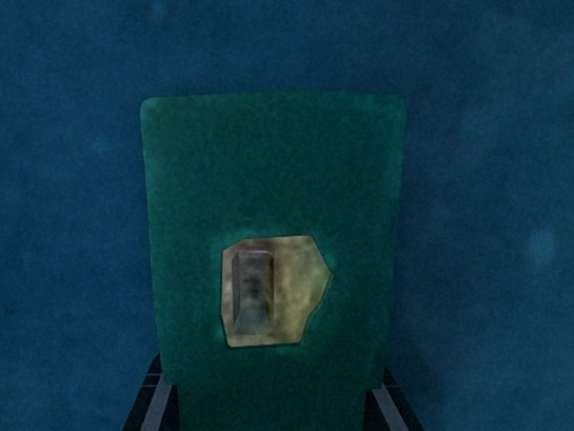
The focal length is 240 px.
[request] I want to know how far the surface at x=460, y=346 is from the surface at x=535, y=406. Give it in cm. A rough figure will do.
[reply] About 5 centimeters apart.
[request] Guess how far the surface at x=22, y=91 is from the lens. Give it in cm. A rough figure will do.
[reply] I'd say 8 centimeters.
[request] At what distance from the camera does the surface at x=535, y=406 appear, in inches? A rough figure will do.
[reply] That's 5 inches.
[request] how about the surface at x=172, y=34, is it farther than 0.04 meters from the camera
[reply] Yep
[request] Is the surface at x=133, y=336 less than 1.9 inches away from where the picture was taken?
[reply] Nope
